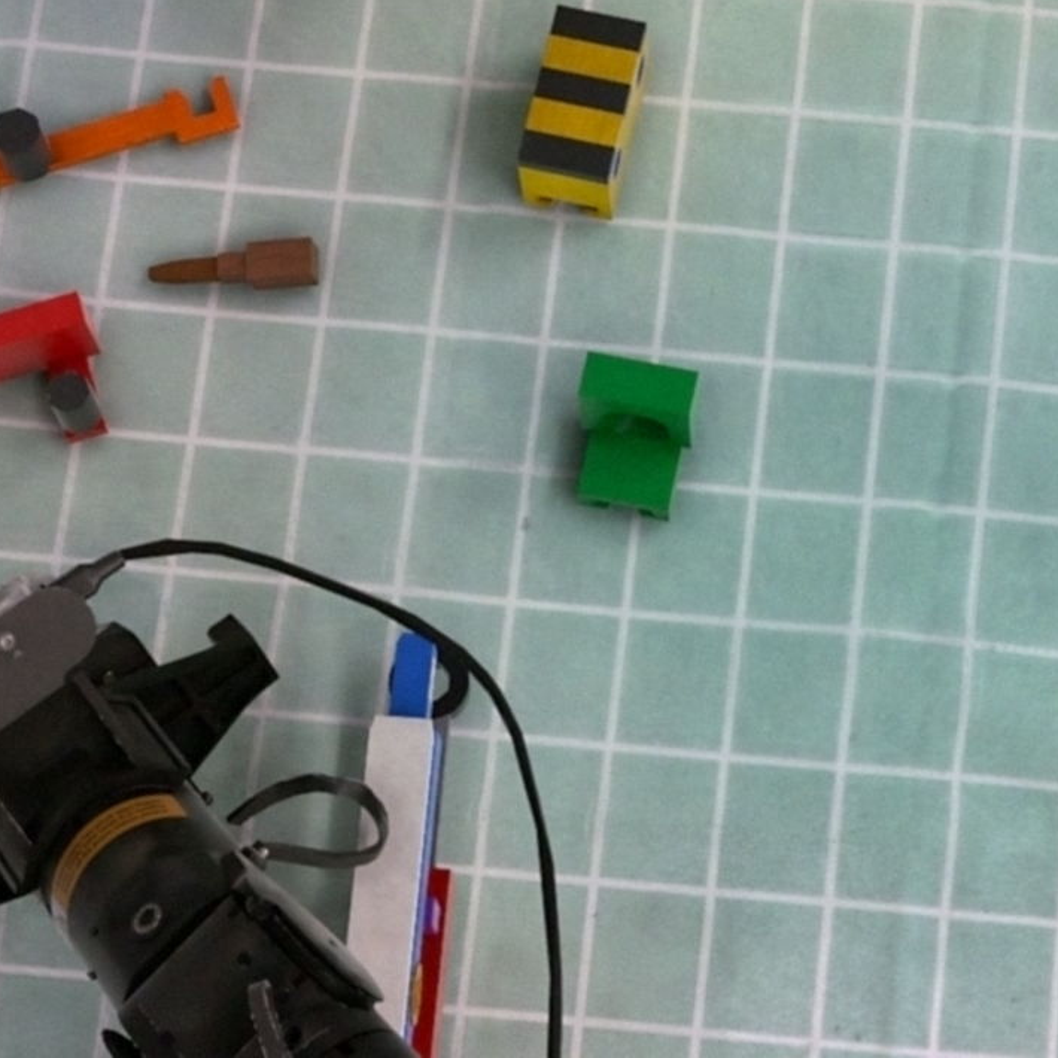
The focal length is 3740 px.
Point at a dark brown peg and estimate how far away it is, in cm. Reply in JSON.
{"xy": [254, 267], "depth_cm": 129.9}
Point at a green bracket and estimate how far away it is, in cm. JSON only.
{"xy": [634, 452], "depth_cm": 127.9}
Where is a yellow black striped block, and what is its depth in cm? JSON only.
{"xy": [569, 146], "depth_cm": 128.5}
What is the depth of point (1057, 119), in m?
1.335
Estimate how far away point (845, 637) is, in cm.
127.5
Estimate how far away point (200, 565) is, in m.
1.280
